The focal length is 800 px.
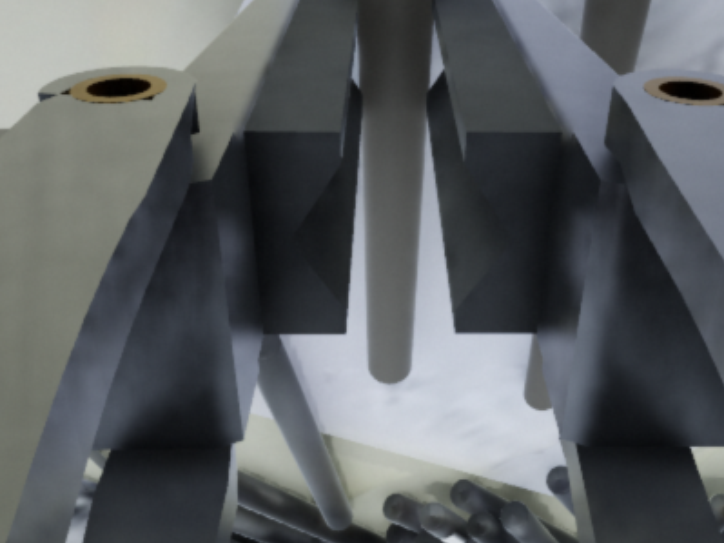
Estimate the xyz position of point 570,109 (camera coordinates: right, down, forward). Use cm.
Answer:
(1.7, -1.3, 6.4)

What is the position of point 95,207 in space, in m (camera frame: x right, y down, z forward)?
(-0.012, -0.003, 0.037)

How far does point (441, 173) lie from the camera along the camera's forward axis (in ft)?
0.312

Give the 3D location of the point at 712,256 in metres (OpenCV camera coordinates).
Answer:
(0.015, -0.001, 0.034)

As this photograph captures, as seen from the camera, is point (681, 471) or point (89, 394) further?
point (681, 471)

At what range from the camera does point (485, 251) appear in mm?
71

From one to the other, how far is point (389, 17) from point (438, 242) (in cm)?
8.2

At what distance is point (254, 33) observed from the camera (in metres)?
0.085

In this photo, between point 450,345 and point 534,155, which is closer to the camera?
point 534,155

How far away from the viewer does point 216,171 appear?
0.173ft

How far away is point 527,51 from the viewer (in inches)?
3.12

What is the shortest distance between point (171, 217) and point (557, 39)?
0.054 m

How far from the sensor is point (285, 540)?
1.065 feet

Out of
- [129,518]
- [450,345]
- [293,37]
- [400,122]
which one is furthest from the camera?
[450,345]

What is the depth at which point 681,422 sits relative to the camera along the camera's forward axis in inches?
2.33

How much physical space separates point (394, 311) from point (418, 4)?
0.074 meters

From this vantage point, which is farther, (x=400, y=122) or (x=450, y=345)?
(x=450, y=345)

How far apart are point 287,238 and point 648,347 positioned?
0.030 meters

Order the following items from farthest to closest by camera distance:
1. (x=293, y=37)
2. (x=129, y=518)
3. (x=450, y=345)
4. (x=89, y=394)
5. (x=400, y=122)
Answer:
(x=450, y=345)
(x=400, y=122)
(x=293, y=37)
(x=129, y=518)
(x=89, y=394)

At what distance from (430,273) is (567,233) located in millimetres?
133

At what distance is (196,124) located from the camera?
56mm

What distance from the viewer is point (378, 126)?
0.409 feet

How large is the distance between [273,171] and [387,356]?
12.2 centimetres
